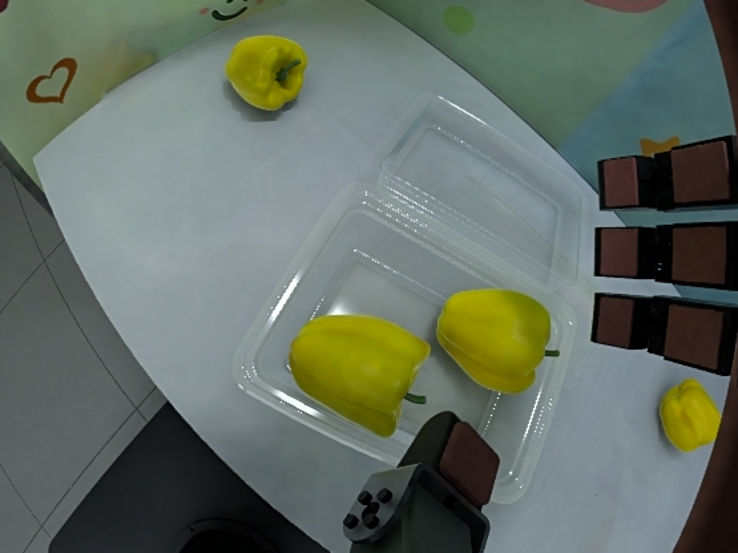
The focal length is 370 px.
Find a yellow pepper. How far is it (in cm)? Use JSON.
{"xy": [354, 350], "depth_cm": 21.3}
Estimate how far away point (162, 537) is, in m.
0.39
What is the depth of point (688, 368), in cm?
40.1
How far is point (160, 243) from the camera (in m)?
0.26
